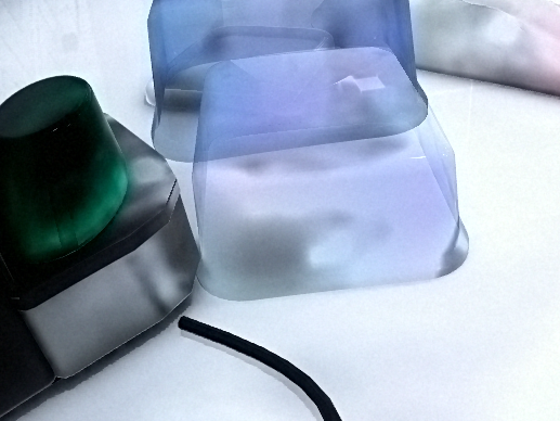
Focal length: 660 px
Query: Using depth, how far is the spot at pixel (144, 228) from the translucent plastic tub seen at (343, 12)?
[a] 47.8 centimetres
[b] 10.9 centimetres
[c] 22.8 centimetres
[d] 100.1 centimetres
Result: [b]
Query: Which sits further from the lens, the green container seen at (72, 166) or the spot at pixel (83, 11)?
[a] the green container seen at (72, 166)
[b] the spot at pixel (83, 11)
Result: [b]
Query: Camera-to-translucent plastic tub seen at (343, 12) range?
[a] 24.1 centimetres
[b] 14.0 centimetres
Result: [a]
